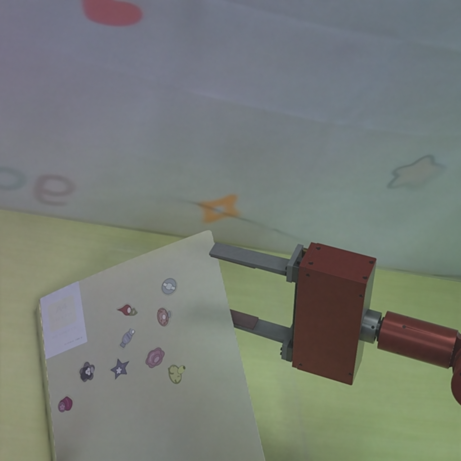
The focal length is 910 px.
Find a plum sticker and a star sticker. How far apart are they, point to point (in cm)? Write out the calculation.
Plum sticker: at (66, 400), depth ≈ 109.7 cm
Star sticker: at (122, 365), depth ≈ 108.6 cm
Offset in the image plane ≈ 8.2 cm
Depth offset = 109.7 - 108.6 = 1.1 cm
Distance = √(offset in the image plane² + depth offset²) = √(8.2² + 1.1²) = 8.3 cm
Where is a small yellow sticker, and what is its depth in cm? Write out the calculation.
Location: (174, 374)
Edges: (173, 384), (176, 363)
Size in pixels = √((176 - 173)² + (384 - 363)²) = 21 px
True size ≈ 2.5 cm
Distance = focal length · true size / size in pixels = 910 · 2.5 / 21 = 108.3 cm
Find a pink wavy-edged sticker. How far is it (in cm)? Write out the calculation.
Location: (157, 356)
Edges: (145, 365), (162, 348)
Size in pixels = √((162 - 145)² + (365 - 348)²) = 24 px
True size ≈ 2.7 cm
Distance = focal length · true size / size in pixels = 910 · 2.7 / 24 = 102.4 cm
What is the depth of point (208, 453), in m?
0.988
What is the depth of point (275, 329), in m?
1.066
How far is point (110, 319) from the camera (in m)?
1.126
